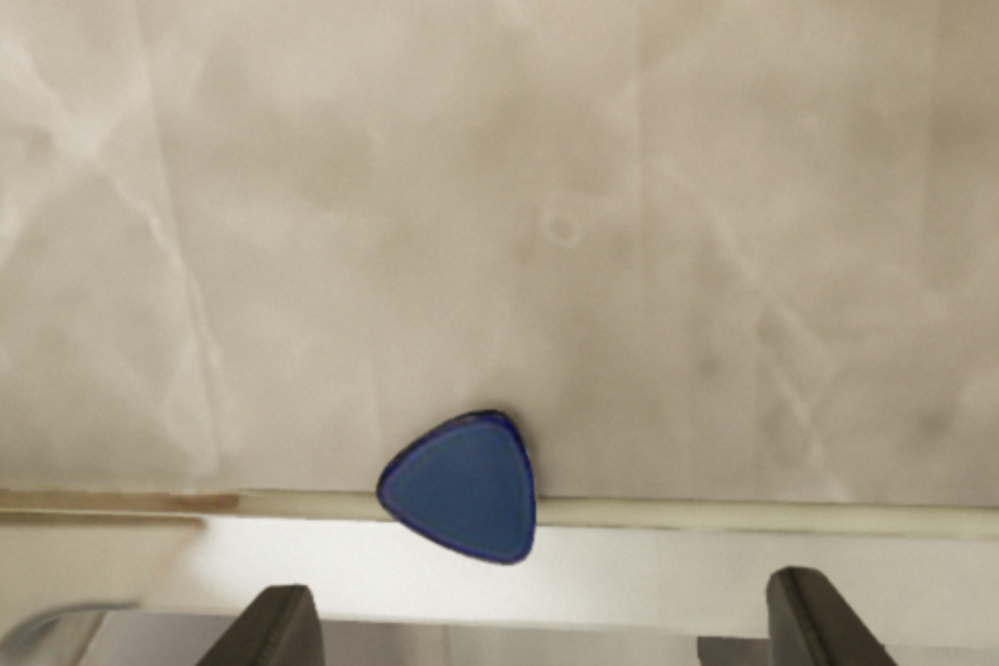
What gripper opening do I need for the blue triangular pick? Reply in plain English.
Somewhere near 2.9 centimetres.

